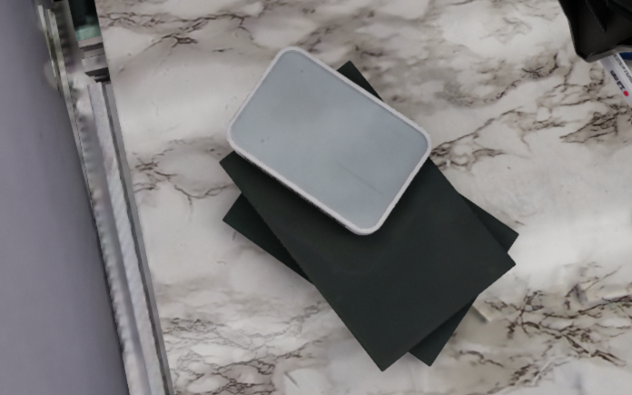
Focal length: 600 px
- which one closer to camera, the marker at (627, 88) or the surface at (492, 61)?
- the marker at (627, 88)
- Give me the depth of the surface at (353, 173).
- 33.7 cm
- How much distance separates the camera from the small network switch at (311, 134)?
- 34.0 cm
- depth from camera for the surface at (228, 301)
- 40.9 cm
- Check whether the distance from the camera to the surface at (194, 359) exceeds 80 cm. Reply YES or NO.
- NO
